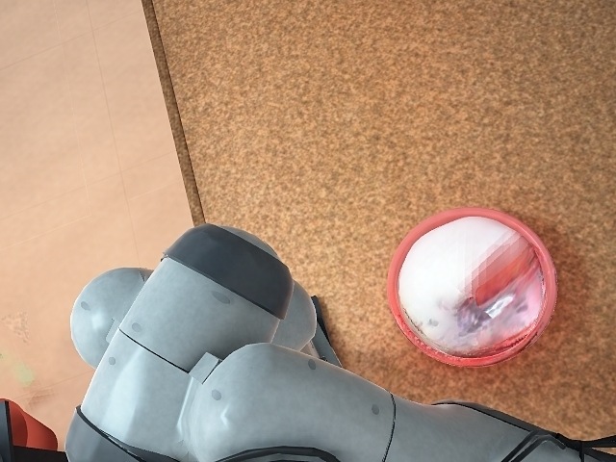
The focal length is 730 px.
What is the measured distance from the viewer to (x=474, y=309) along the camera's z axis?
1090 mm

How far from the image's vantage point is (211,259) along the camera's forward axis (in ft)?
1.700

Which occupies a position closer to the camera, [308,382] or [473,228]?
[308,382]

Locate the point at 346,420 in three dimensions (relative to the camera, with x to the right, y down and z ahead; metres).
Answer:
(0.024, 0.116, 0.445)

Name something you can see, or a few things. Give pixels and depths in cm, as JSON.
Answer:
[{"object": "red basin", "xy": [481, 212], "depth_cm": 114.7}]

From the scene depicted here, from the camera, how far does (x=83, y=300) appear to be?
605mm

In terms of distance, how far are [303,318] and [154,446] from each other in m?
0.365

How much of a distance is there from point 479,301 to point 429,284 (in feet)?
0.262

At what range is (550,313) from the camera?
42.00 inches

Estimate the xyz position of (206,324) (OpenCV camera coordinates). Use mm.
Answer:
(-71, 65, 507)

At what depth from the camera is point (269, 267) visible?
52.9 centimetres

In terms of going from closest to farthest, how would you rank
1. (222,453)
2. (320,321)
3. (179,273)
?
(222,453)
(179,273)
(320,321)

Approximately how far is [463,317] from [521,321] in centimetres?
8.4

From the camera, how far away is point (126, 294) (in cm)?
59.6

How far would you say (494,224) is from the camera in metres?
1.142

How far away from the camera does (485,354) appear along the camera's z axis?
1081 mm

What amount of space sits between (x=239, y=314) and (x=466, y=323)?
2.112 feet

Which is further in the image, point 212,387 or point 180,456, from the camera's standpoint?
point 180,456
